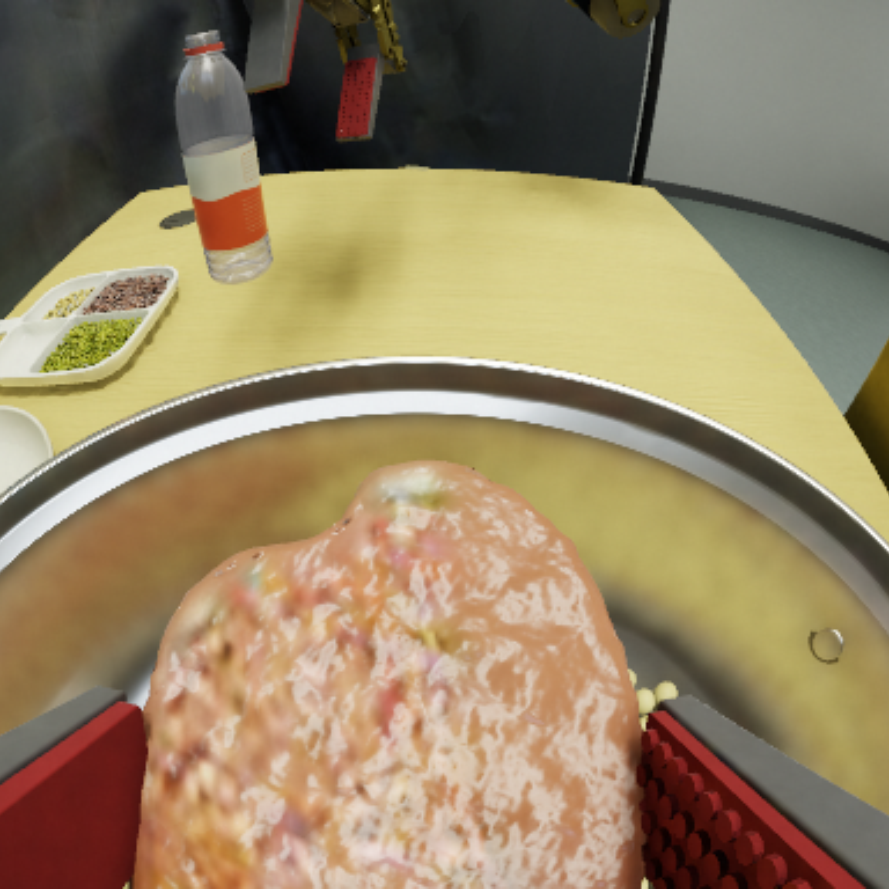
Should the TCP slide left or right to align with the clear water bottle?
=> In this image, the clear water bottle sits on the gripper's left.
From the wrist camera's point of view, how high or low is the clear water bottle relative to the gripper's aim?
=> From the hand camera's perspective, the clear water bottle is offset from the gripper centerline by 281mm up.
